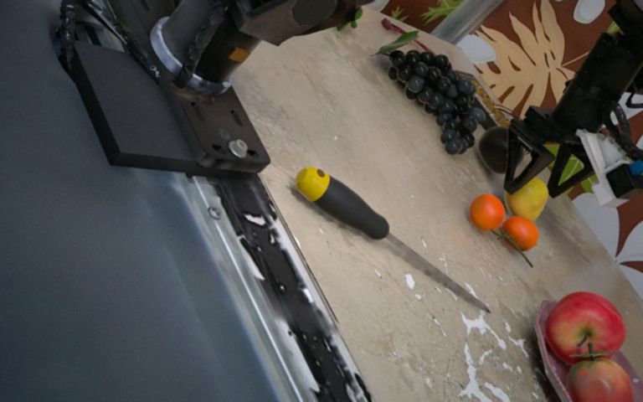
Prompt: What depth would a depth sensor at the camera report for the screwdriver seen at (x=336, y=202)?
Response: 61.0 cm

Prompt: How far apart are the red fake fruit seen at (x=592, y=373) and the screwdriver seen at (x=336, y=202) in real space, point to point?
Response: 27.8 cm

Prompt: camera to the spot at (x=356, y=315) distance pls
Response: 56.8 cm

